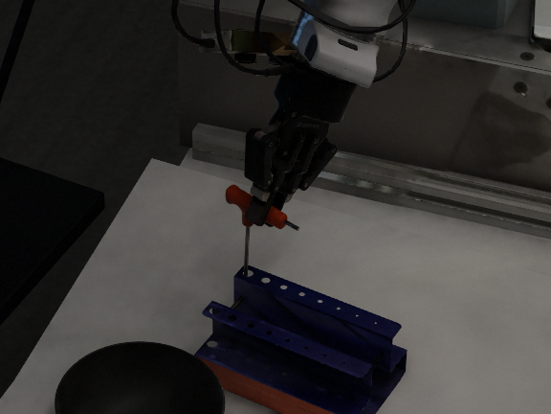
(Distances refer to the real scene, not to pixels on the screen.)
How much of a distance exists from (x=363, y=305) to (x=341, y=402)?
0.617 ft

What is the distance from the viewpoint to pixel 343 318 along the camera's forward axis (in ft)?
7.083

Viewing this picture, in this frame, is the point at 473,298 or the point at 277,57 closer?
the point at 277,57

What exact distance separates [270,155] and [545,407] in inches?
15.75

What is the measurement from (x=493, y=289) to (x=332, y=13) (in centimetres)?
43.5

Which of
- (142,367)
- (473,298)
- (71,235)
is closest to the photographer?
(142,367)

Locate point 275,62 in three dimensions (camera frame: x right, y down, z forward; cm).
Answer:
(0.0, -14.9, 216.0)

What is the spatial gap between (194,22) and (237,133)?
0.506ft

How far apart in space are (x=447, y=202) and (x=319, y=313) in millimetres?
309

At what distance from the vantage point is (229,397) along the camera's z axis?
218.0 cm

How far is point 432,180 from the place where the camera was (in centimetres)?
241.2

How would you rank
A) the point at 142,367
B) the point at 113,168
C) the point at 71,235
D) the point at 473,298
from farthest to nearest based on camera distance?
the point at 113,168 > the point at 71,235 > the point at 473,298 > the point at 142,367

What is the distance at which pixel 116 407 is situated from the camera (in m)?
2.151

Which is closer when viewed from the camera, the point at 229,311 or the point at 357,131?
the point at 229,311

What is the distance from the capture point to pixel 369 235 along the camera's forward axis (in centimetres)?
239.6

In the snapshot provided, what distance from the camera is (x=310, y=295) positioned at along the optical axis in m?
2.186

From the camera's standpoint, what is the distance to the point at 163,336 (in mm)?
2249

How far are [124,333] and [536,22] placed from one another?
0.578m

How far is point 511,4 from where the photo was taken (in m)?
2.375

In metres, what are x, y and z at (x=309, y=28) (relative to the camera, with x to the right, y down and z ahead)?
(0.033, -0.176, 2.053)

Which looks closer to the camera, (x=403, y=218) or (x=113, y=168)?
(x=403, y=218)

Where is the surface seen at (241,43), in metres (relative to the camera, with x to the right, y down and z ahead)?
(-0.034, -0.163, 2.085)

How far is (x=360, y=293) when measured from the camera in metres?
2.308
